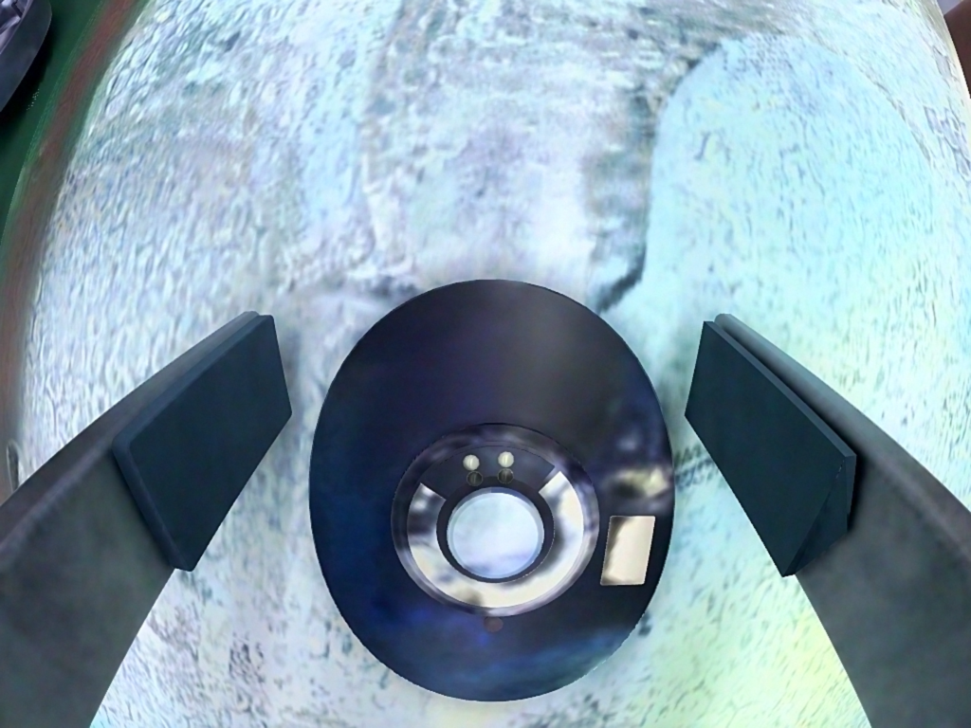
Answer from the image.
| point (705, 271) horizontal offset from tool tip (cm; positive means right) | 5.0 |
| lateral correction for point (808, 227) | right |
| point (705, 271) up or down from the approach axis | up |
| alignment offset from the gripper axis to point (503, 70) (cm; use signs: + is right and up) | 0.4, 5.9 |
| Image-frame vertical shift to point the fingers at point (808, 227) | up |
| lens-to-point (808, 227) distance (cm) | 9.4 |
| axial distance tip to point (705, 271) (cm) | 2.1 |
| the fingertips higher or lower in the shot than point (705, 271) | lower |
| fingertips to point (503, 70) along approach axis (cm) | 4.3 |
